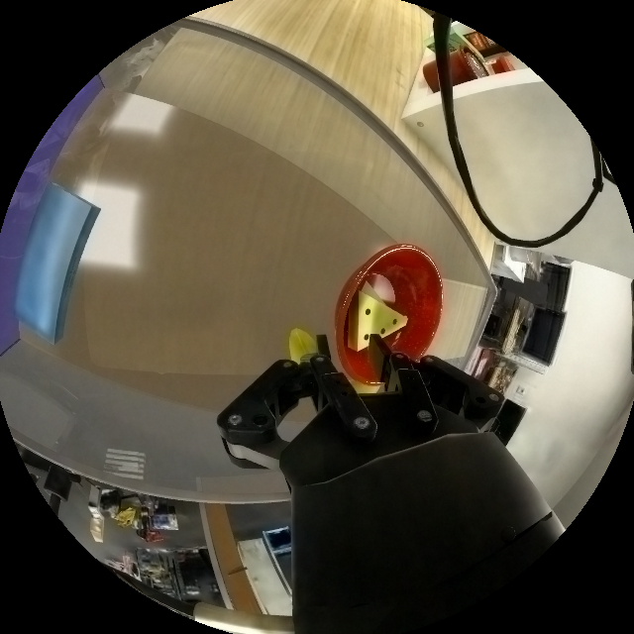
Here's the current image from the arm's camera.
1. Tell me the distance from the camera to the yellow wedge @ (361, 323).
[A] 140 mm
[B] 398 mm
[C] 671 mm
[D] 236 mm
[D] 236 mm
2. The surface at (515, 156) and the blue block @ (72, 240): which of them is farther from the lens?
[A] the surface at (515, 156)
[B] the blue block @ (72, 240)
[A] the surface at (515, 156)
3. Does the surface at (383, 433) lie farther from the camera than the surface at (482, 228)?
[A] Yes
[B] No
[B] No
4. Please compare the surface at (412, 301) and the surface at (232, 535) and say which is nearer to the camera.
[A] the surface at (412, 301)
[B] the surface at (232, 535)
[A] the surface at (412, 301)
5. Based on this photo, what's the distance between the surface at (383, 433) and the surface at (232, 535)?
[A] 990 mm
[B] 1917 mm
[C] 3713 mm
[B] 1917 mm
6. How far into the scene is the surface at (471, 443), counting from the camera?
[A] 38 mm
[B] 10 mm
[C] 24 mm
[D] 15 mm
[A] 38 mm
